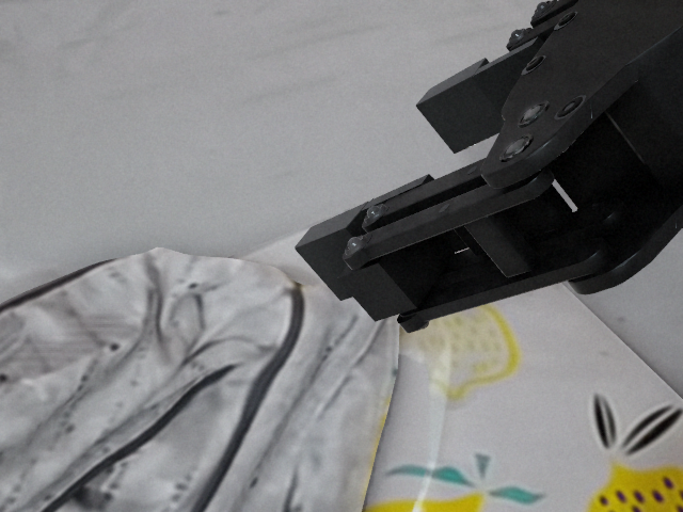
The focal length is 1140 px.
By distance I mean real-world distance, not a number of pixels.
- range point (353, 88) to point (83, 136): 9 cm
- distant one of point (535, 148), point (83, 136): Point (83, 136)
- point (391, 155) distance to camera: 37 cm
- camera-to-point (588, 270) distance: 17 cm
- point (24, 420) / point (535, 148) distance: 17 cm
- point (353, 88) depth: 40 cm
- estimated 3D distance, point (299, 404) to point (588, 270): 13 cm
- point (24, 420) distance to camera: 28 cm
